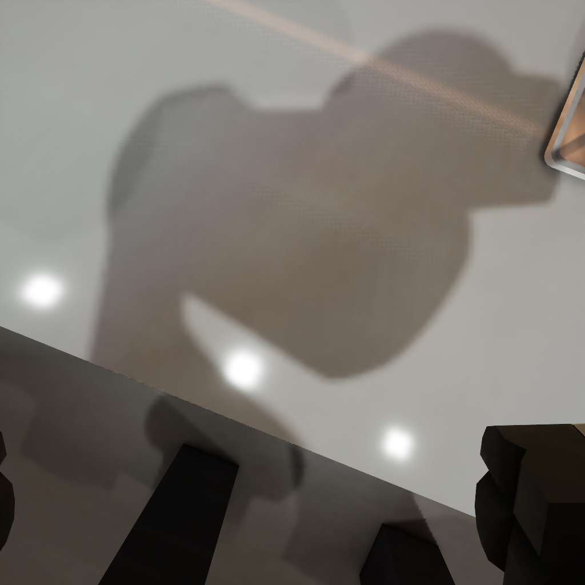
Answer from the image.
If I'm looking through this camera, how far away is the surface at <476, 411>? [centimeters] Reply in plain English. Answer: The camera is separated from the surface at <476, 411> by 34.9 centimeters.
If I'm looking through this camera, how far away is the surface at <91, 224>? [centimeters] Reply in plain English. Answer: The camera is separated from the surface at <91, 224> by 34.3 centimeters.
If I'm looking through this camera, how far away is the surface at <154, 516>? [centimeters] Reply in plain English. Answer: The camera is separated from the surface at <154, 516> by 91.3 centimeters.
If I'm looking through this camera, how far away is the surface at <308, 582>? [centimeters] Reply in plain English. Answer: The camera is separated from the surface at <308, 582> by 125.2 centimeters.
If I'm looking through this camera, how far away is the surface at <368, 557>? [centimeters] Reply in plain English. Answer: The camera is separated from the surface at <368, 557> by 123.5 centimeters.
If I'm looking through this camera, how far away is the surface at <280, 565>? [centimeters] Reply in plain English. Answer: The camera is separated from the surface at <280, 565> by 125.0 centimeters.
